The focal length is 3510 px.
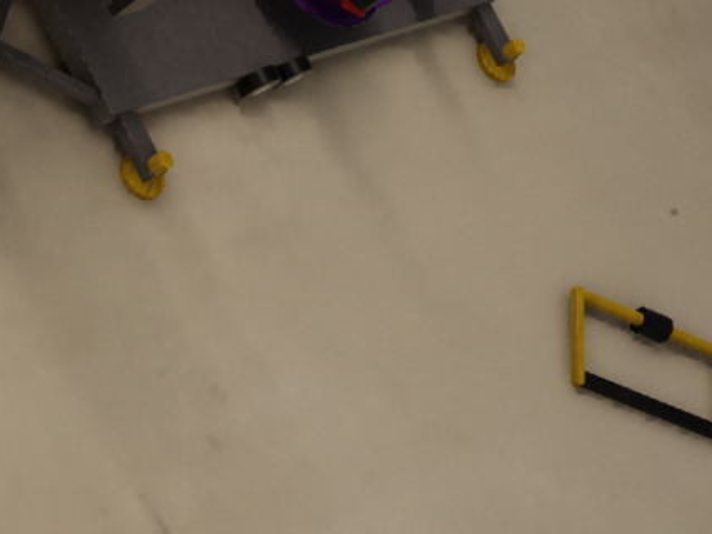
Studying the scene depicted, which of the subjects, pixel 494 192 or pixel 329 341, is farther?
pixel 494 192

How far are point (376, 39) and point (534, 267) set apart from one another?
5.63 inches

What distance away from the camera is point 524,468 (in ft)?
5.66

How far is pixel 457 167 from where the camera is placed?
179.0cm

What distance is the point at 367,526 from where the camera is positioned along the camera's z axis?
1635 mm

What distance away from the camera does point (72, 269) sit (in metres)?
1.58

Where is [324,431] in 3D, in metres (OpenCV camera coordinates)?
(-0.015, 0.077, 1.643)

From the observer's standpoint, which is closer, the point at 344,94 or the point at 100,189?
the point at 100,189

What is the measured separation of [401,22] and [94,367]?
30.8cm

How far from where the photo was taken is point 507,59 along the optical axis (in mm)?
1833

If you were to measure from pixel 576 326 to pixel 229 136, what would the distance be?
22.0cm

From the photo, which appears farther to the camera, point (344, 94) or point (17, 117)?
point (344, 94)

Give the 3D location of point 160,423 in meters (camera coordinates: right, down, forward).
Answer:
(-0.087, 0.070, 1.575)

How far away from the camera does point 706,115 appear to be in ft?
6.41

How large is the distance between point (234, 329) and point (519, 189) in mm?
242

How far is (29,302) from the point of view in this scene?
1.55 meters

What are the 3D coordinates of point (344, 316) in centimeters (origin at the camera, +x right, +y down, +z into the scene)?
(-0.6, 2.4, 168.6)

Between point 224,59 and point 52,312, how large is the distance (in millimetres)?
183

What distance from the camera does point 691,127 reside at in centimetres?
193.9

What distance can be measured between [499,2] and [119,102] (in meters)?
0.32

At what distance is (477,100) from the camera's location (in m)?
1.82
